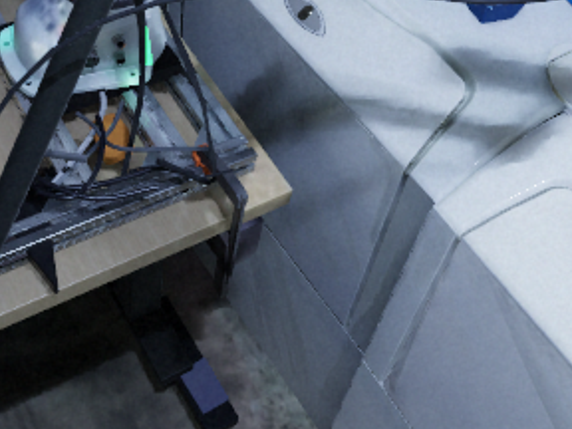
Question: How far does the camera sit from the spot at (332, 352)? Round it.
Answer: 60in

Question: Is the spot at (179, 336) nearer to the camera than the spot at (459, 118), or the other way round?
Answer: the spot at (459, 118)

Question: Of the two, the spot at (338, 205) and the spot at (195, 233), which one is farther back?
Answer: the spot at (338, 205)

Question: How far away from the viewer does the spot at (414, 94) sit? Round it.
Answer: 43in

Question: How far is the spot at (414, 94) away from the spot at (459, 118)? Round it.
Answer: 3in

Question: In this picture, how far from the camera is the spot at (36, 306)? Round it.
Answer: 38in

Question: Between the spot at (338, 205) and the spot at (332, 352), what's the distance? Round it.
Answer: 14in

